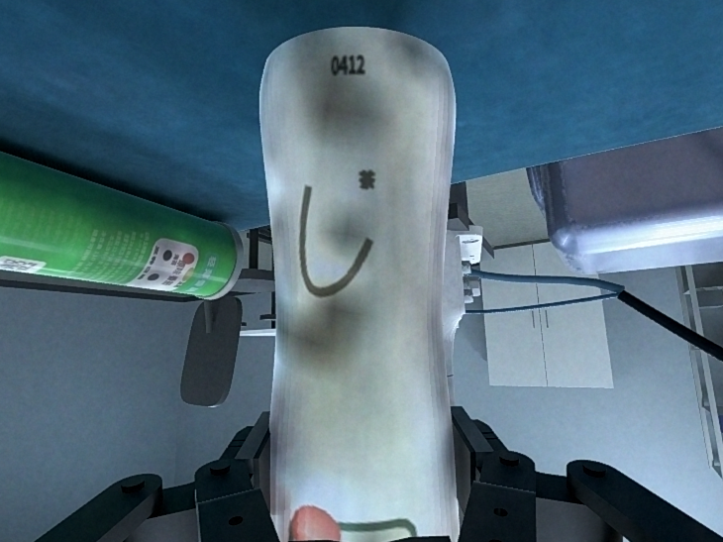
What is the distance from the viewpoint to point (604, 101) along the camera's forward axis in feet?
0.672

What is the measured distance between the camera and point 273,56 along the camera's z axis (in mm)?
114

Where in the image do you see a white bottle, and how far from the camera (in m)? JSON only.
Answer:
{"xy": [335, 311], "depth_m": 0.108}

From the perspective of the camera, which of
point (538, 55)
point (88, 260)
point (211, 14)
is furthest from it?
point (88, 260)

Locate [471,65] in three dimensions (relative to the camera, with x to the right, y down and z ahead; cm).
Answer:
(4.7, -8.8, 17.6)

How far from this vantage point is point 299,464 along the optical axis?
0.111 meters

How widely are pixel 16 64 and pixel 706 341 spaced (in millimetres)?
600

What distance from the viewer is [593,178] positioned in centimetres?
40.4

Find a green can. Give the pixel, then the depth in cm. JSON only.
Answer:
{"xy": [143, 238], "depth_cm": 27.8}

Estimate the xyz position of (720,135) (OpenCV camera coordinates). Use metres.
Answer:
(0.314, -0.119, 0.357)

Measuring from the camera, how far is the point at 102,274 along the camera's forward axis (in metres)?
0.271

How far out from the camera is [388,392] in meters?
0.108

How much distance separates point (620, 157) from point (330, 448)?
0.416 m

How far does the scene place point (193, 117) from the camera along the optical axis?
0.209 m

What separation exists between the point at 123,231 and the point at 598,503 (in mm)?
282

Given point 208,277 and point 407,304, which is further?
point 208,277

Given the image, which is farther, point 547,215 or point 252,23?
point 547,215

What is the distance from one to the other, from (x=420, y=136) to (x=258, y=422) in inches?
3.97

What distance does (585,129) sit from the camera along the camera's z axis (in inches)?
9.11
